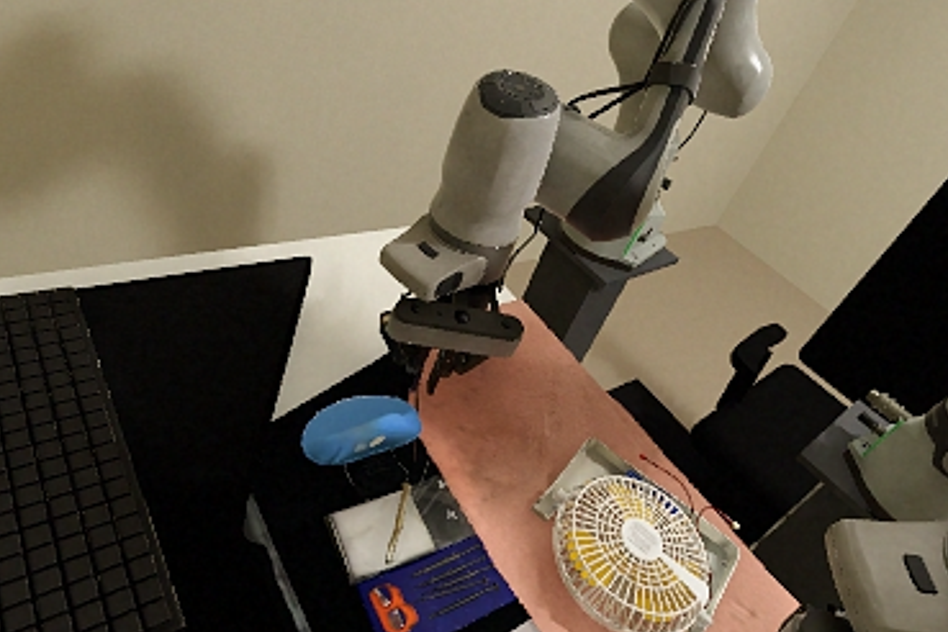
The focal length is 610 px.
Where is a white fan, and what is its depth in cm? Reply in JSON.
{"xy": [620, 556], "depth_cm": 58.0}
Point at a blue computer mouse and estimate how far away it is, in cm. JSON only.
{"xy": [332, 443], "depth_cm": 62.5}
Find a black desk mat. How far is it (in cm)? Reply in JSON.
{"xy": [199, 340], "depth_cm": 69.3}
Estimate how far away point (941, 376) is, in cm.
138.6
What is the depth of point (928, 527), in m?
0.326
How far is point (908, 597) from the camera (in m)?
0.294
